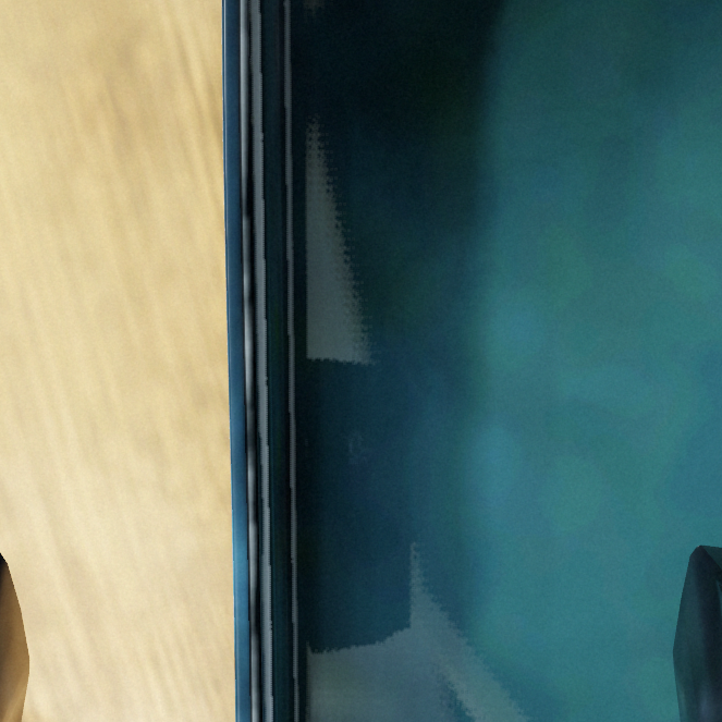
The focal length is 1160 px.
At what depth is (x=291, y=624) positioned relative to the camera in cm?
15.0

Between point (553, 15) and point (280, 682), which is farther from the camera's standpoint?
point (553, 15)

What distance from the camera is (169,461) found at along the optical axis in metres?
0.155

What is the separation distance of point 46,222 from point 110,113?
0.016 meters

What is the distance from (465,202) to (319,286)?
0.022 metres

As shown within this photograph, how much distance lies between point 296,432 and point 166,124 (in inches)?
1.68

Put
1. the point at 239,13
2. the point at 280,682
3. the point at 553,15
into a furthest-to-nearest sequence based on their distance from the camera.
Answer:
the point at 553,15 → the point at 280,682 → the point at 239,13

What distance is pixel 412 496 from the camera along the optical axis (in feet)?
0.499

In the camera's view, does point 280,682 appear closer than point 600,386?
Yes

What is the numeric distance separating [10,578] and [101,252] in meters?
0.058

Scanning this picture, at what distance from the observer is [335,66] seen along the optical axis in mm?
144

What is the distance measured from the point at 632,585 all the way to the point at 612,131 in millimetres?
62

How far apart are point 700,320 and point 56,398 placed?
0.284 feet

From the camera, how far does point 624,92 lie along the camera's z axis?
0.151m

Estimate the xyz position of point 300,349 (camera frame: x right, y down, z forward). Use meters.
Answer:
(-0.008, -0.001, 0.147)

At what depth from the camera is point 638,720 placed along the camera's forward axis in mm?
162

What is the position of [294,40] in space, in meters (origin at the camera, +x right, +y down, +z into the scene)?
(-0.008, -0.039, 0.143)

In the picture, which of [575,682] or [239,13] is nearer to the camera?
[239,13]

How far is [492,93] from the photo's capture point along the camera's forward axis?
148 mm

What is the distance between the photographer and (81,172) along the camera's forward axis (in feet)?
0.489

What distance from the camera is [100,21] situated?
0.147m

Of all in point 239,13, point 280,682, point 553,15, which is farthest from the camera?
point 553,15

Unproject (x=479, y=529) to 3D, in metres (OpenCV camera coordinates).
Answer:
(0.016, 0.023, 0.154)
